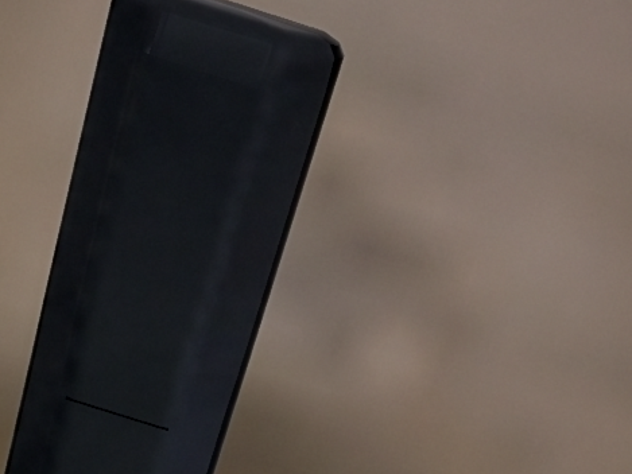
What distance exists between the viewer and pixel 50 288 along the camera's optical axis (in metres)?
0.221

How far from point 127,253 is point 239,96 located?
0.123 feet

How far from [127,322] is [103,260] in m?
0.013

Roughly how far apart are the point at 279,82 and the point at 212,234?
0.031 metres

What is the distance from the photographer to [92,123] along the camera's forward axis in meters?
0.208

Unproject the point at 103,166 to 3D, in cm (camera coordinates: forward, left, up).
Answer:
(20.3, 4.0, 1.3)

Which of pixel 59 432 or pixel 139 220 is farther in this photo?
pixel 59 432

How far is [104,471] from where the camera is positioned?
0.223 meters

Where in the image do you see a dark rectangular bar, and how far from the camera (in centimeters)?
(167, 255), 20.3 centimeters

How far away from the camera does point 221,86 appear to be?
19.2 centimetres

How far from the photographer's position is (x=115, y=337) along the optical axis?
0.684 ft

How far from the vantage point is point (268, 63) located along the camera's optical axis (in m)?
0.193

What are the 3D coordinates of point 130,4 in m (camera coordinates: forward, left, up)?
(0.200, 0.034, 0.043)

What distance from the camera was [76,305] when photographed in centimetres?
20.9

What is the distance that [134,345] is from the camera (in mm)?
209

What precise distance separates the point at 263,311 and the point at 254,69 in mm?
54

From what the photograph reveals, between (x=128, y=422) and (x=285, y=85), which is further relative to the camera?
(x=128, y=422)

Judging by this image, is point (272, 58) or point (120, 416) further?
point (120, 416)
